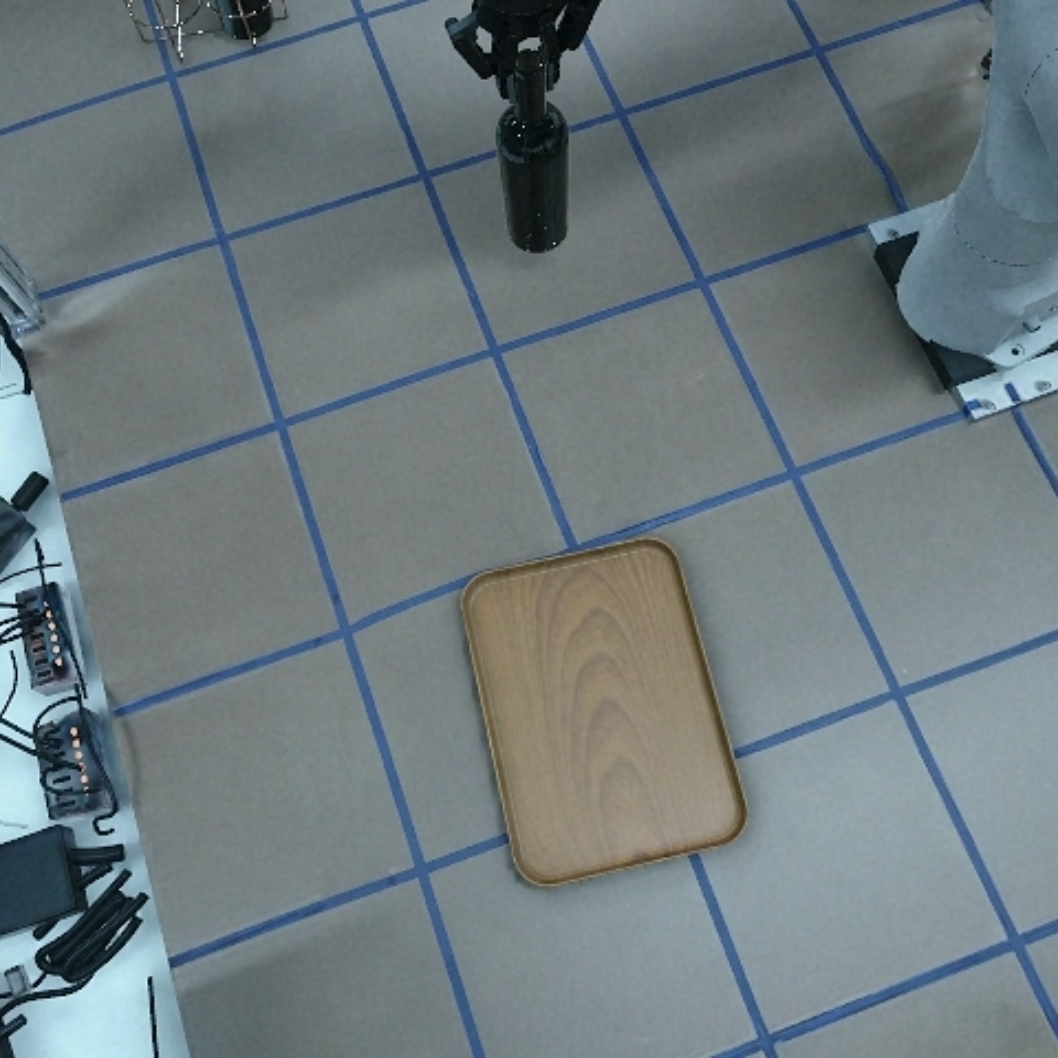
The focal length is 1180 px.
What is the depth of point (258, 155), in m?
1.36
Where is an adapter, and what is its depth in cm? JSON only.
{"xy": [12, 527], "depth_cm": 126.9}
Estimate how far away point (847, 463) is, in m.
1.20
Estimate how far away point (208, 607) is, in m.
1.18
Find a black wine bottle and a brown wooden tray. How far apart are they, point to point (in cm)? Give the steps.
Black wine bottle: pixel (541, 157), depth: about 110.1 cm
Brown wooden tray: pixel (607, 741), depth: about 111.1 cm
Difference across the image: about 55.2 cm
Depth difference = 111.1 - 110.1 = 1.0 cm
Straight-line distance = sqrt(difference across the image^2 + depth difference^2) = sqrt(55.2^2 + 1.0^2) = 55.2 cm
